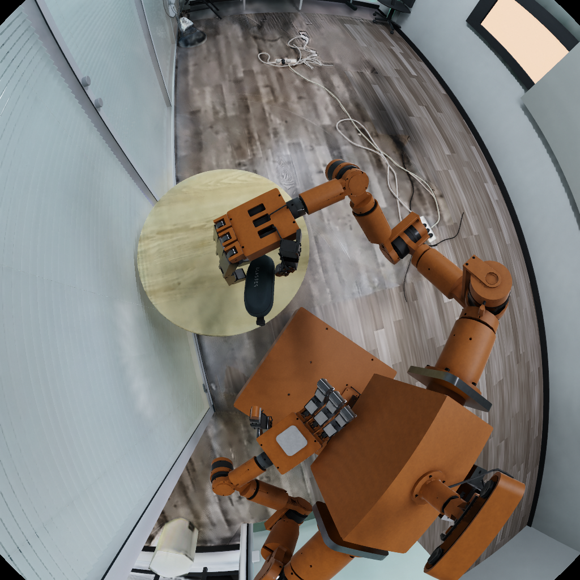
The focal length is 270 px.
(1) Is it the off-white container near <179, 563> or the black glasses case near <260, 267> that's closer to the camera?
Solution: the black glasses case
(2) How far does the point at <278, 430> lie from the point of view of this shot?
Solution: approximately 24.0 in
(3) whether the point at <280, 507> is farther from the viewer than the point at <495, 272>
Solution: yes
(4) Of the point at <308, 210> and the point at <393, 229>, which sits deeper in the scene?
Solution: the point at <393, 229>
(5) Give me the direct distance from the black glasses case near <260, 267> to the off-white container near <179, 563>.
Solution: approximately 67.7 in
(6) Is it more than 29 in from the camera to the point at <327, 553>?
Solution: no
